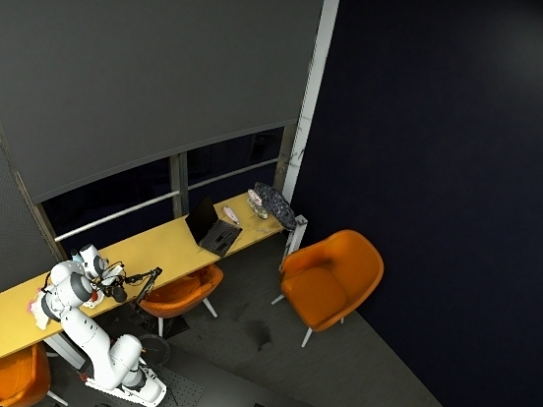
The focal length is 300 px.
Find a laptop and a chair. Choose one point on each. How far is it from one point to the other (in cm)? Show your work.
Laptop: pixel (211, 227), depth ~ 209.5 cm
Chair: pixel (321, 289), depth ~ 221.4 cm
Difference in the image plane ~ 95.2 cm
Depth difference = 221.4 - 209.5 = 11.9 cm
Straight-line distance = sqrt(difference in the image plane**2 + depth difference**2) = sqrt(95.2**2 + 11.9**2) = 95.9 cm
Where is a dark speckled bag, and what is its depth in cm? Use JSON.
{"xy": [278, 211], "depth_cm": 210.4}
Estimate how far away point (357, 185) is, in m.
2.069
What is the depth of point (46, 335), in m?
1.404
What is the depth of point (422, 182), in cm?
160.4
